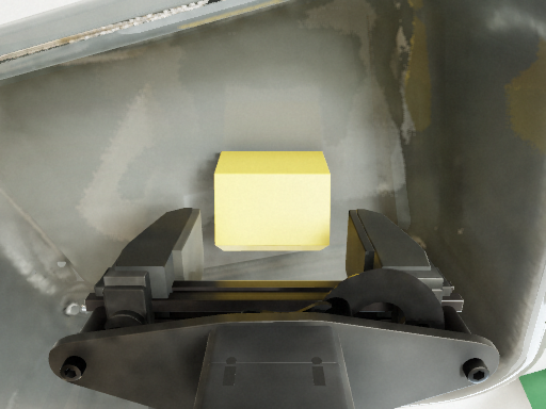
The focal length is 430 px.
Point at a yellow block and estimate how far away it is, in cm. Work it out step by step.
Location: (272, 191)
Endpoints: (214, 200), (330, 200)
Size in pixels = 330 - 214 = 116 px
Physical size ≈ 4.0 cm
Distance = focal length * physical size / size in pixels = 430 * 4.0 / 116 = 14.8 cm
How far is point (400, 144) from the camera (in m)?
0.170
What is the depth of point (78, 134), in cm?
16.8
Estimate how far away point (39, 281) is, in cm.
21.3
